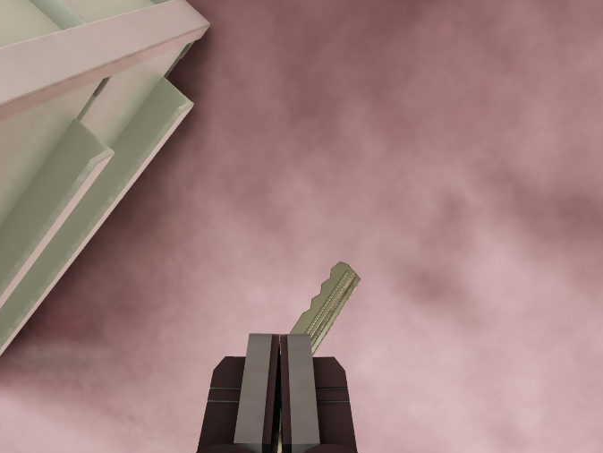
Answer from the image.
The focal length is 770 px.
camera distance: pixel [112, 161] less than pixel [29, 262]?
no

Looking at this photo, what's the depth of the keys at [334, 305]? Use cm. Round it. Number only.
21

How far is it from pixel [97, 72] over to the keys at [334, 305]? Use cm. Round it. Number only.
9

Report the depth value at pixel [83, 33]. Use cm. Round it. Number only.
19

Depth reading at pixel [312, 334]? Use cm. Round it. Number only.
21

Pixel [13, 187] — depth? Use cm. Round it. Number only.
21

